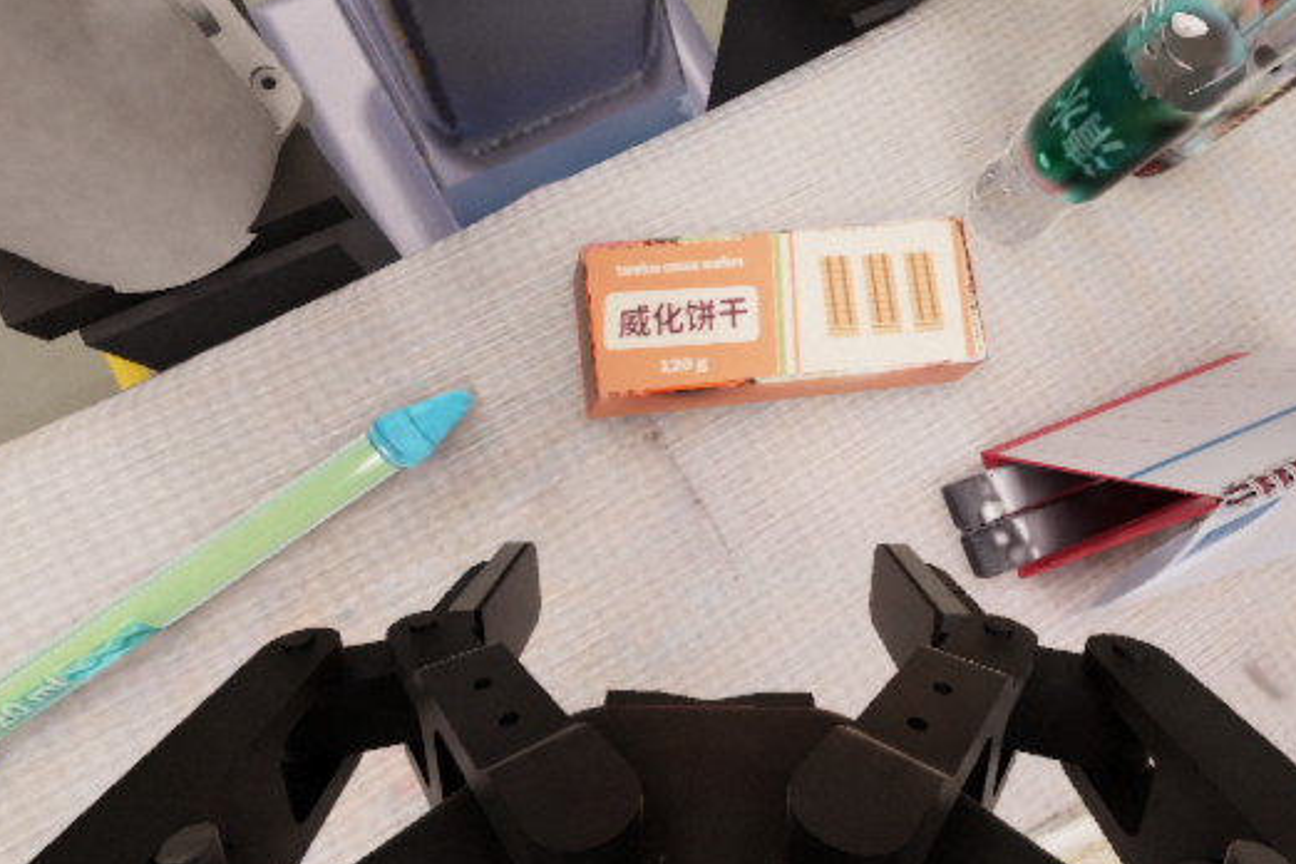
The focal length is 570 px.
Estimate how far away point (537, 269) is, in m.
0.336
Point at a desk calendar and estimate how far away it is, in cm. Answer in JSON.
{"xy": [1292, 438], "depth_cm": 24.9}
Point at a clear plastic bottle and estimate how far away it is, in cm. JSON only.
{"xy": [1078, 137], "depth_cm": 27.7}
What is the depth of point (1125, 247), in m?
0.384
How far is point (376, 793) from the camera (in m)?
0.298
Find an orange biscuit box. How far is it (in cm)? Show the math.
Pixel: (698, 353)
Opposite edges: (576, 332), (977, 292)
Size in the image = √((977 − 576)² + (332 − 292)²) = 403 px
Physical size ≈ 23.0 cm
Depth = focal length × physical size ÷ size in the image = 570 × 23.0 ÷ 403 = 32.5 cm
